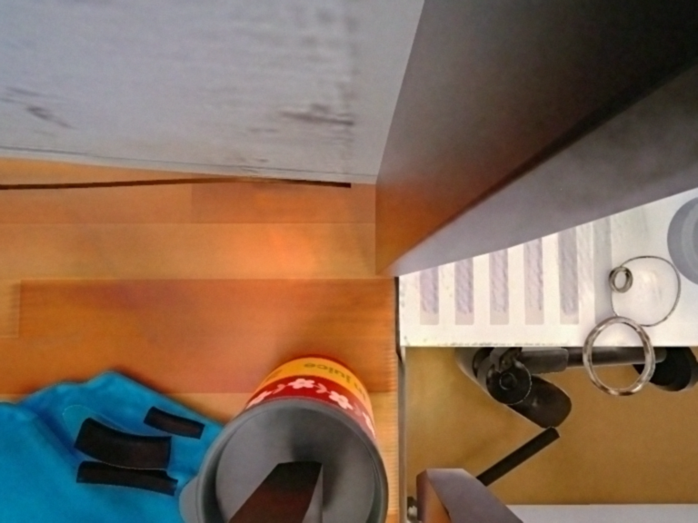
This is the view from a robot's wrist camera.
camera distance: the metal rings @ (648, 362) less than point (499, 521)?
no
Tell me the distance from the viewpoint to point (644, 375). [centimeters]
15.2 centimeters
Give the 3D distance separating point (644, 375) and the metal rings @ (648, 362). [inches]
0.3 inches
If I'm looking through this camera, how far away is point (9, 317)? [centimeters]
15.5 centimeters
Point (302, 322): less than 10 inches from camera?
yes
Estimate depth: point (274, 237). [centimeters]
15.7 centimeters
